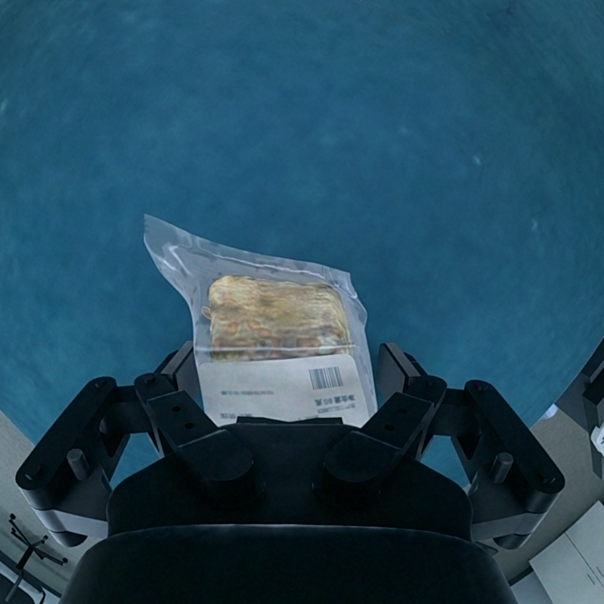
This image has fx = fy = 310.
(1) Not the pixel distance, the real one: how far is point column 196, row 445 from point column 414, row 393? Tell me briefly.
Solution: Straight line: 7 centimetres.
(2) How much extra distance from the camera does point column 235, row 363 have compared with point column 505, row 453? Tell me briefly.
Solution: 5 centimetres, approximately.
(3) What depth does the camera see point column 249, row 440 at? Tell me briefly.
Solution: Close to 7 centimetres.
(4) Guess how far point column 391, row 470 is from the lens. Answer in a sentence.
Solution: The depth is 6 centimetres.
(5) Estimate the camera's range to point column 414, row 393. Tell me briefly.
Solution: Depth: 10 centimetres.
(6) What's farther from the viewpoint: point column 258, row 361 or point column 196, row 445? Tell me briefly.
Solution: Probably point column 258, row 361.
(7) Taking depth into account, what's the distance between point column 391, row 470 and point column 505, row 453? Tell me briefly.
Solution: Around 3 centimetres.
